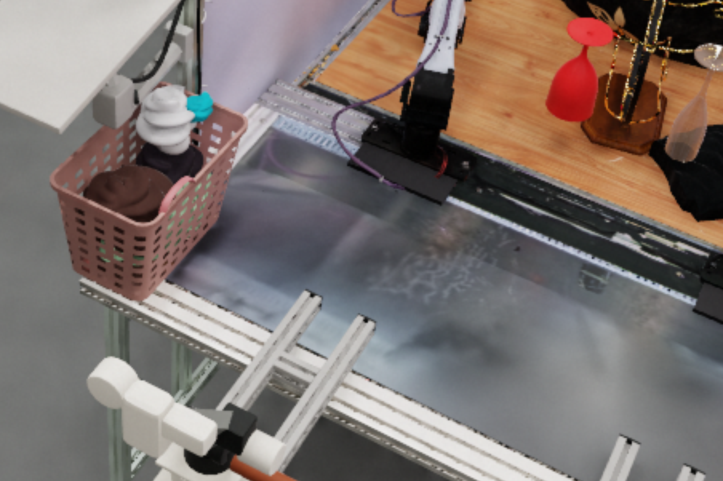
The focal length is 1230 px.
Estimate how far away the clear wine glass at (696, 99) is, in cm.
218.6
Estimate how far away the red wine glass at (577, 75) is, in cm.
212.3
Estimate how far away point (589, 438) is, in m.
1.73
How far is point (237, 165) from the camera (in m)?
2.11
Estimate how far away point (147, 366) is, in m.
2.73
